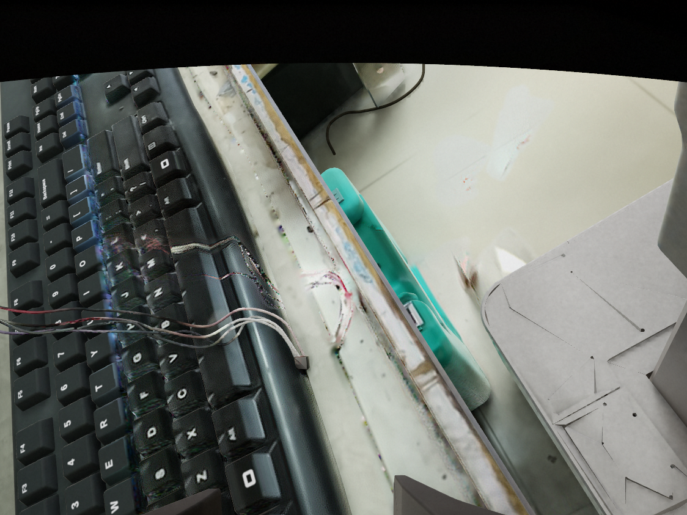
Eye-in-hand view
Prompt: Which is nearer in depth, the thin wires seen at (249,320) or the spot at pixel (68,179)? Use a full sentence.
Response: Of the thin wires seen at (249,320) and the spot at pixel (68,179), the shallower in depth is the thin wires seen at (249,320).

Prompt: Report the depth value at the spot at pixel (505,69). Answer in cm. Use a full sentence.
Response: From the viewpoint of this photo, the spot at pixel (505,69) is 116.4 cm away.

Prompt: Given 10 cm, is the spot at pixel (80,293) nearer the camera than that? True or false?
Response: false

